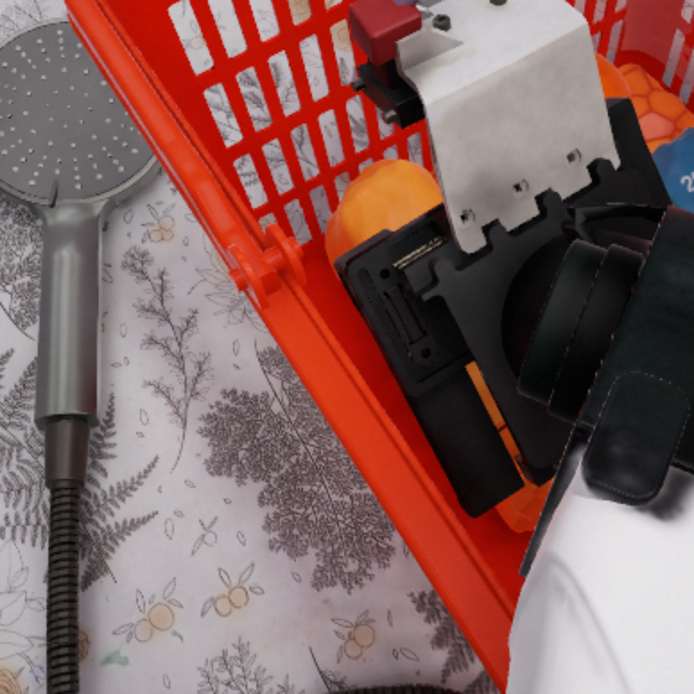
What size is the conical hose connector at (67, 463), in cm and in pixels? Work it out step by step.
Physical size ≈ 3.2 cm
Opposite edges: (67, 421), (67, 487)
Apparent size = 487 - 421 = 66 px
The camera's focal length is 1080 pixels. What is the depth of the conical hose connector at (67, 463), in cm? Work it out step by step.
Distance = focal length · physical size / apparent size = 1080 · 3.2 / 66 = 52.4 cm
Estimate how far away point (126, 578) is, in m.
0.516
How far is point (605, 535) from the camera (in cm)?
14.8
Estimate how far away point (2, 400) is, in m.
0.566
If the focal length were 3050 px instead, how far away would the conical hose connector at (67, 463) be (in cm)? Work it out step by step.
Distance = focal length · physical size / apparent size = 3050 · 3.2 / 66 = 147.9 cm
